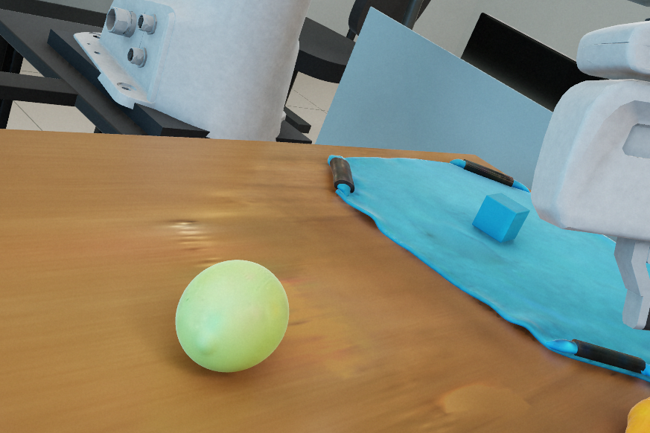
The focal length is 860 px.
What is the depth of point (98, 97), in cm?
74.0
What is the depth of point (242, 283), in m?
0.350
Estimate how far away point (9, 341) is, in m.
0.332
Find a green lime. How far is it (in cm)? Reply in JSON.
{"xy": [210, 318], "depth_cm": 34.0}
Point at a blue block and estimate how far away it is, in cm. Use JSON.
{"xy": [495, 213], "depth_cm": 66.3}
